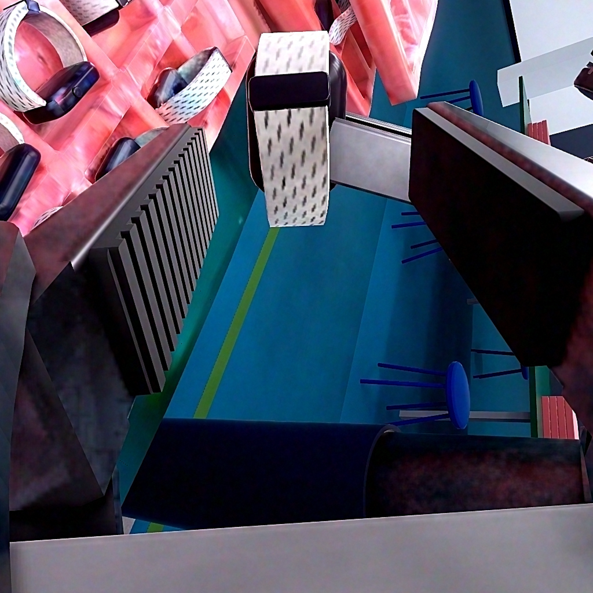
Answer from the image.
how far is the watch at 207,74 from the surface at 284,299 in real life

I'd say 60.1 inches.

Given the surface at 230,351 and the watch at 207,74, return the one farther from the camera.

The surface at 230,351 is the more distant one.

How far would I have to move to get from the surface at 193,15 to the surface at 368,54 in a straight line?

Roughly 9.8 inches in a straight line.

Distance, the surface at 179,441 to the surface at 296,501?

Estimated: 9.6 inches.

